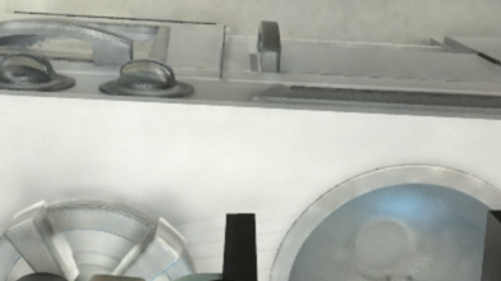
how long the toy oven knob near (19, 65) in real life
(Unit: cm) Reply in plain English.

A ruler laid along the toy oven knob near (19, 65) would read about 3.1 cm.

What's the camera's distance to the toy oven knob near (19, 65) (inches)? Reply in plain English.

Relative to the camera, the toy oven knob near (19, 65) sits at a depth of 16.1 in.

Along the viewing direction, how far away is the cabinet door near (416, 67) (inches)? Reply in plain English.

Along the camera's viewing axis, the cabinet door near (416, 67) is 21.7 in out.

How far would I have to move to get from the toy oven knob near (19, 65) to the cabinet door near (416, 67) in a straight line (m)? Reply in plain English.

The real-world distance between the toy oven knob near (19, 65) and the cabinet door near (416, 67) is approximately 0.311 m.

